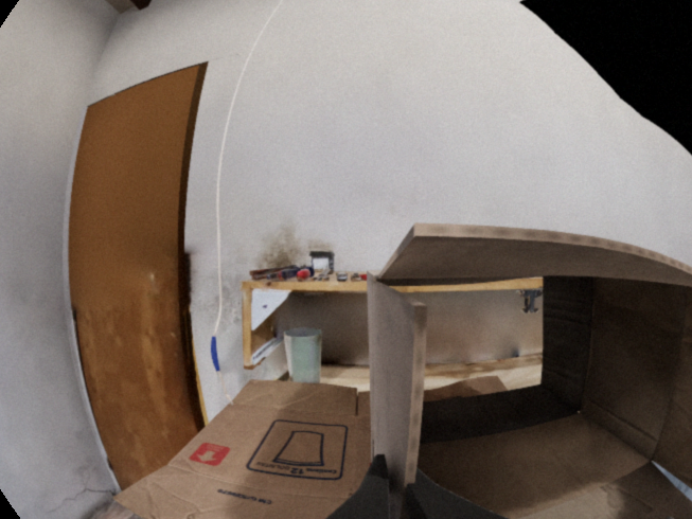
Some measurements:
Prompt: What depth would a depth sensor at the camera report for the pale green tumbler at pixel (298,349)?
A: 1.966m B: 3.469m C: 1.114m D: 0.631m
Response: D

Prompt: How far is the surface at (605,411) from me, looking through this camera?
A: 0.248m B: 0.070m C: 0.132m
Response: A

Prompt: Which is the closer of the two, the surface at (230,404) or the surface at (348,481)?
A: the surface at (348,481) B: the surface at (230,404)
Response: A

Prompt: Camera-to-surface at (300,405) range?
A: 1.098m B: 4.764m C: 2.287m D: 0.527m
Response: D

Prompt: distance camera the surface at (649,415)
A: 0.030m B: 0.172m C: 0.097m D: 0.054m
Response: B

Prompt: Estimate how far from the lens the surface at (479,417) is.
A: 0.500m B: 0.710m C: 0.248m D: 0.352m
Response: D

